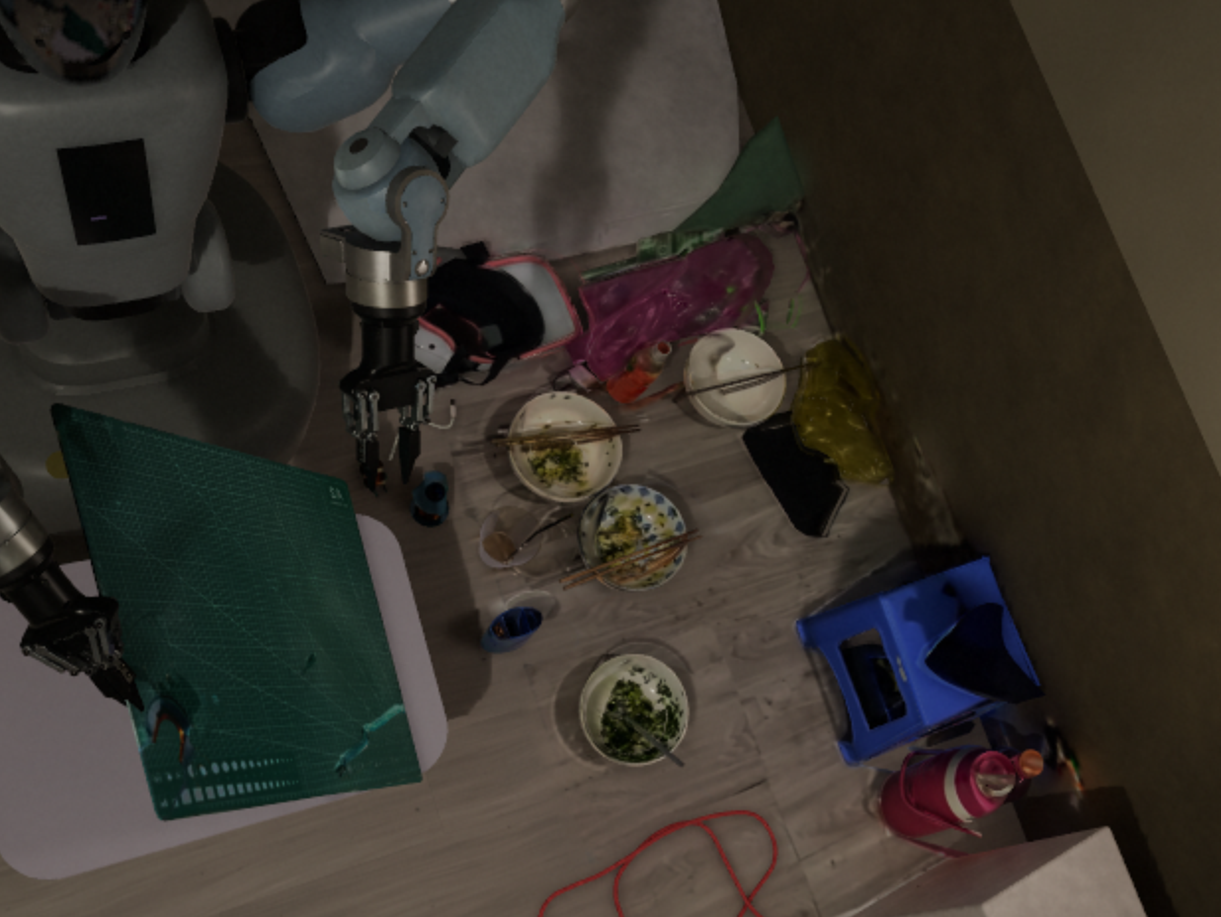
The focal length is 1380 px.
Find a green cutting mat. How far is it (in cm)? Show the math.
Pixel: (216, 631)
Opposite edges: (197, 440), (290, 800)
Size in pixels = sqrt((290 - 197)**2 + (800 - 440)**2) = 372 px
Physical size ~ 42.9 cm
Depth = focal length * physical size / size in pixels = 1380 * 42.9 / 372 = 159.1 cm
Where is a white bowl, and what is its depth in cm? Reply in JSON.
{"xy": [672, 692], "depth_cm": 229.3}
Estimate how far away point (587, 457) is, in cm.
241.1
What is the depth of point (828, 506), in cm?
254.3
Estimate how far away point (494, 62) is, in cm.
126.8
